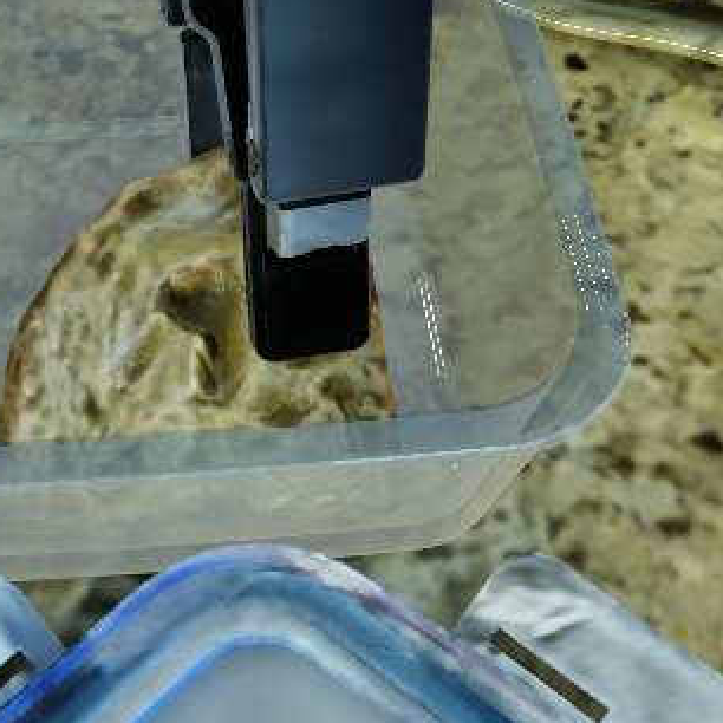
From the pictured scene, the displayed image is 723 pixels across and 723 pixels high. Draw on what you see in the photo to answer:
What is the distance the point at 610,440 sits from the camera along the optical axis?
35.9 centimetres

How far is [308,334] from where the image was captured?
294 mm

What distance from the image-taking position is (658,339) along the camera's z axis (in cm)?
37.8

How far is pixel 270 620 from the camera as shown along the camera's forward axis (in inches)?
12.53

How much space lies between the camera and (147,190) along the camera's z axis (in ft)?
1.121

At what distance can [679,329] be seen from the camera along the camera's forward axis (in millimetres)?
381

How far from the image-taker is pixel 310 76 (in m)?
0.236

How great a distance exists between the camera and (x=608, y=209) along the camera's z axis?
404mm

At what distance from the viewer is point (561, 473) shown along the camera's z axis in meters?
0.353
